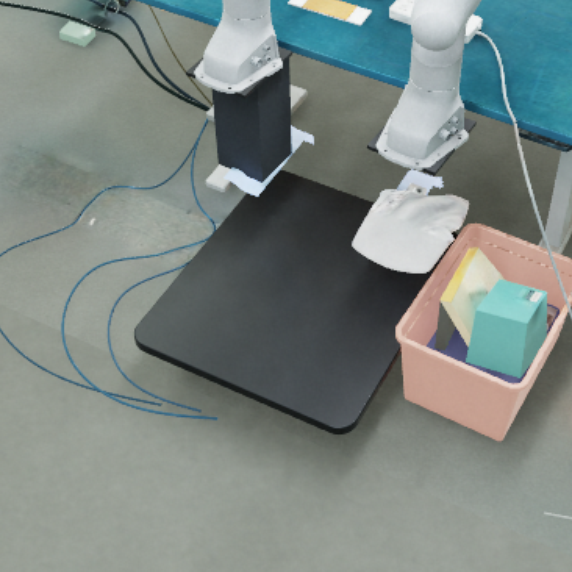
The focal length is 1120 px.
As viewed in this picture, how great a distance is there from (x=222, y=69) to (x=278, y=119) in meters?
0.276

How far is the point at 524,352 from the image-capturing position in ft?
8.905

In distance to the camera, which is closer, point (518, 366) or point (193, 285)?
point (518, 366)

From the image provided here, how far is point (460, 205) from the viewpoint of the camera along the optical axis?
2.775 meters

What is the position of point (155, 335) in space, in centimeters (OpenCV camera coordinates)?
(-32.6, 12.3, 283.6)

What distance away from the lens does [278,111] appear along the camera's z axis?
9.211 ft

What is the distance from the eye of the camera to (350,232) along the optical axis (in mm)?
3061

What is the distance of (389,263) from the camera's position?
8.714 ft

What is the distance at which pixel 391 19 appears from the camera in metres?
2.798

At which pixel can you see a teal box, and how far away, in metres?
(522, 324), 2.649 metres

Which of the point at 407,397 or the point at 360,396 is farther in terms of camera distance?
the point at 407,397

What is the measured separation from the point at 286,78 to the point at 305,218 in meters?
0.468

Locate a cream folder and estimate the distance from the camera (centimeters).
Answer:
(466, 289), 275.2 centimeters

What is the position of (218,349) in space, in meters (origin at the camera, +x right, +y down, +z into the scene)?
(-0.168, 0.157, 2.801)

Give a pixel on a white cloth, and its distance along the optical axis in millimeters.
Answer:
(405,238), 2694 millimeters

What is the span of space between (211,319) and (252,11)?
79.0cm

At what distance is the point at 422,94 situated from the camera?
2.391 metres

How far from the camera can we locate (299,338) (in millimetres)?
2817

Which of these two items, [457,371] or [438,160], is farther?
[457,371]

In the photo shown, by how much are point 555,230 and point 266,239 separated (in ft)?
2.727
